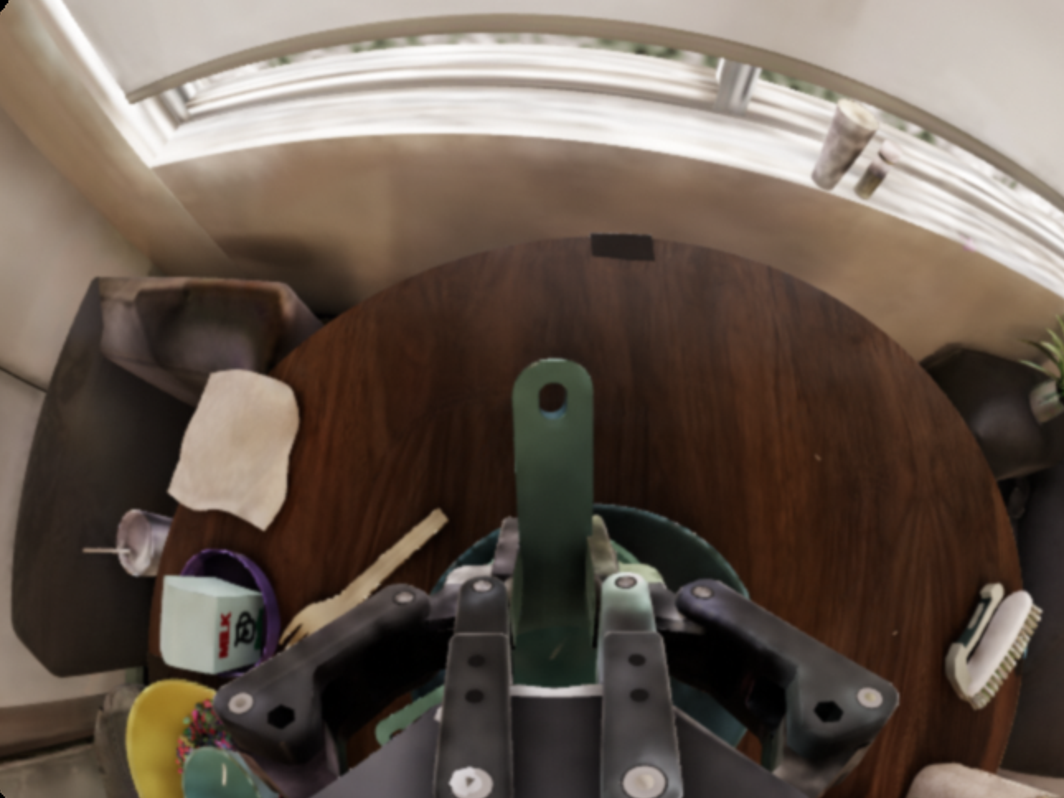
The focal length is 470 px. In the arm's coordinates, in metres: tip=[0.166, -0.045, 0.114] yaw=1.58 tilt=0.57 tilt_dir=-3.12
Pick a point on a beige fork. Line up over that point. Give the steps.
Beige fork: pixel (355, 597)
Where the gripper would land: (554, 548)
Error right in the image ≈ -0.127 m
Error up in the image ≈ -0.037 m
Image right, in the arm's axes = (cos(yaw), sin(yaw)) = (cos(1.58), sin(1.58)) = (-0.009, 1.000)
Image up, in the arm's axes = (-sin(yaw), cos(yaw)) = (-1.000, -0.009)
Move = error right · image right + error up · image up = -0.127 · (-0.009, 1.000) + (-0.037) · (-1.000, -0.009) = (0.038, -0.127) m
Goal = tip + move = (0.166, -0.045) + (0.038, -0.127) = (0.204, -0.172) m
Length of the move = √(0.038² + (-0.127)²) = 0.133 m
Lined up before the move (within 0.02 m)? 0.133 ≥ 0.02, so no
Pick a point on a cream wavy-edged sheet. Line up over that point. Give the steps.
Cream wavy-edged sheet: pixel (249, 419)
Where the gripper would land: (554, 548)
Error right in the image ≈ -0.226 m
Error up in the image ≈ 0.081 m
Image right, in the arm's axes = (cos(yaw), sin(yaw)) = (cos(1.58), sin(1.58)) = (-0.009, 1.000)
Image up, in the arm's axes = (-sin(yaw), cos(yaw)) = (-1.000, -0.009)
Move = error right · image right + error up · image up = -0.226 · (-0.009, 1.000) + 0.081 · (-1.000, -0.009) = (-0.079, -0.227) m
Goal = tip + move = (0.166, -0.045) + (-0.079, -0.227) = (0.087, -0.272) m
Length of the move = √((-0.079)² + (-0.227)²) = 0.240 m
Lined up before the move (within 0.02 m)? 0.240 ≥ 0.02, so no
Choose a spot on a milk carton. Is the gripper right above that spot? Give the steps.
Milk carton: pixel (215, 627)
Where the gripper would land: (554, 548)
Error right in the image ≈ -0.202 m
Error up in the image ≈ -0.064 m
Image right, in the arm's axes = (cos(yaw), sin(yaw)) = (cos(1.58), sin(1.58)) = (-0.009, 1.000)
Image up, in the arm's axes = (-sin(yaw), cos(yaw)) = (-1.000, -0.009)
Move = error right · image right + error up · image up = -0.202 · (-0.009, 1.000) + (-0.064) · (-1.000, -0.009) = (0.066, -0.201) m
Goal = tip + move = (0.166, -0.045) + (0.066, -0.201) = (0.232, -0.246) m
Length of the move = √(0.066² + (-0.201)²) = 0.212 m
Lined up (within 0.02 m)? 0.212 ≥ 0.02, so no
